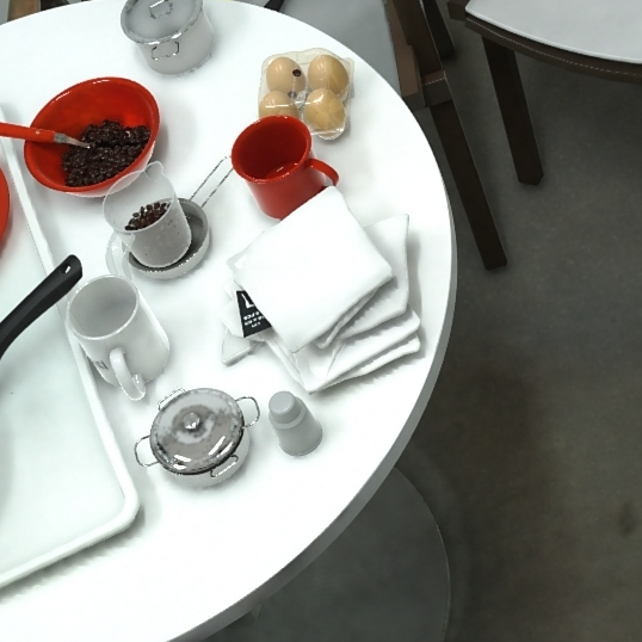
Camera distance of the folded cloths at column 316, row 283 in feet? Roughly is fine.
8 feet.

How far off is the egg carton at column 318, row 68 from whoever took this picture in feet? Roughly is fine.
8 feet.

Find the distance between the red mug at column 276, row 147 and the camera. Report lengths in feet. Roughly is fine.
8 feet.

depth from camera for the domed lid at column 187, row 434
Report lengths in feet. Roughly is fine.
8 feet.

